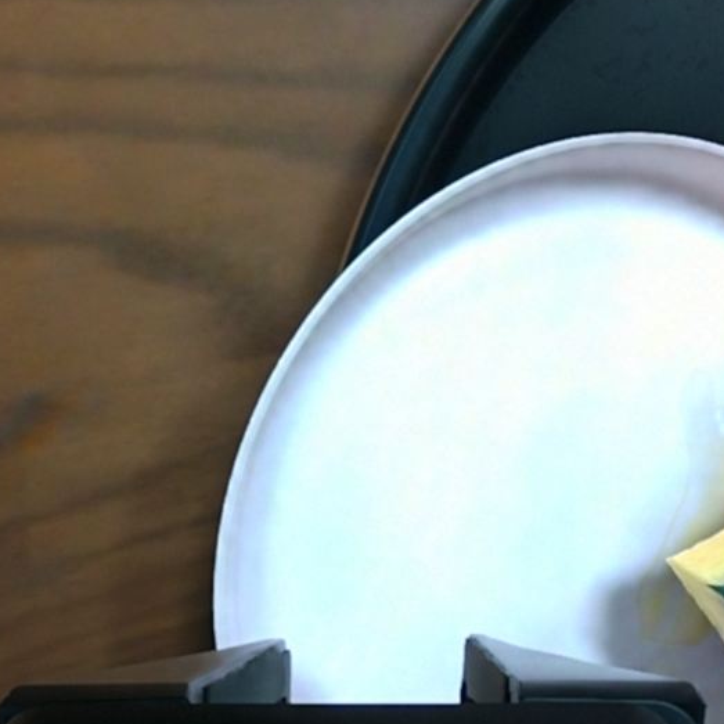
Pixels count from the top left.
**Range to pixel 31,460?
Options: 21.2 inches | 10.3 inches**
10.3 inches

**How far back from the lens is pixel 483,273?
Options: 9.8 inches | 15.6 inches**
9.8 inches

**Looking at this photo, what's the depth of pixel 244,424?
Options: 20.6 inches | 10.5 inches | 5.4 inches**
10.5 inches

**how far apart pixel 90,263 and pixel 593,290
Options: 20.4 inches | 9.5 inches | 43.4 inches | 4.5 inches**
4.5 inches

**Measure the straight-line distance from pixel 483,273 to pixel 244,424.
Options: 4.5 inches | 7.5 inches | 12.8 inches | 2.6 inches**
2.6 inches

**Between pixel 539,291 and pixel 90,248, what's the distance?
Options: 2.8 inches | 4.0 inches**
4.0 inches

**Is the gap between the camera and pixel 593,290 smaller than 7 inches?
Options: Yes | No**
No

